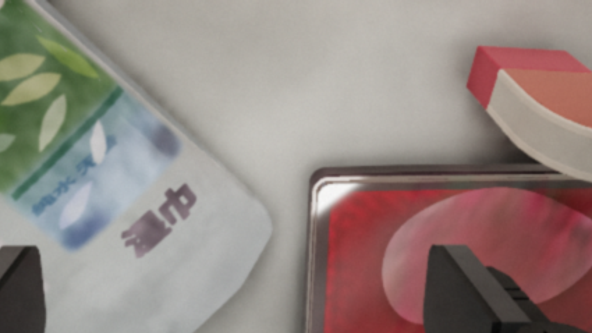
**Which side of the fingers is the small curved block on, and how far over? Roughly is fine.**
9 cm right

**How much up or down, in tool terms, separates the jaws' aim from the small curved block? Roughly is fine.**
3 cm up

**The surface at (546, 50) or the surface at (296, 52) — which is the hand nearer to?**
the surface at (296, 52)

